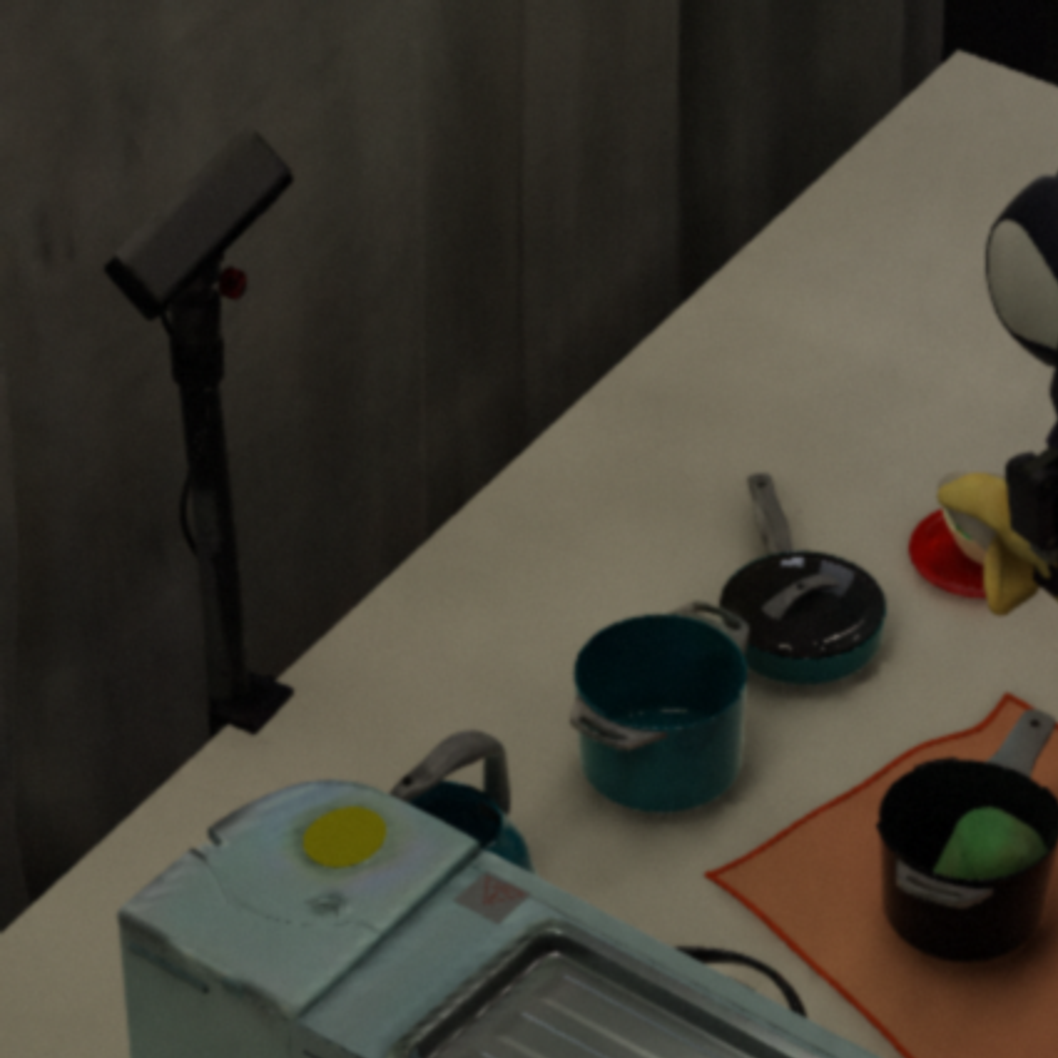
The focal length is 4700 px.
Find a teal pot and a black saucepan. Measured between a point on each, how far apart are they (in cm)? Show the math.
Teal pot: pixel (658, 675), depth ≈ 314.1 cm
Black saucepan: pixel (1001, 909), depth ≈ 295.2 cm
Gap in the image plane ≈ 26.9 cm
Depth gap = 314.1 - 295.2 = 18.9 cm
Total distance = sqrt(gap in the image plane^2 + depth gap^2) = sqrt(26.9^2 + 18.9^2) = 32.9 cm
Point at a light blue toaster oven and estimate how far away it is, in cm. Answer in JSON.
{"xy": [317, 982], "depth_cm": 266.2}
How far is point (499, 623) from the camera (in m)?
3.22
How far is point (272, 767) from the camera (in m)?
3.10
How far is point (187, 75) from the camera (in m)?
2.97
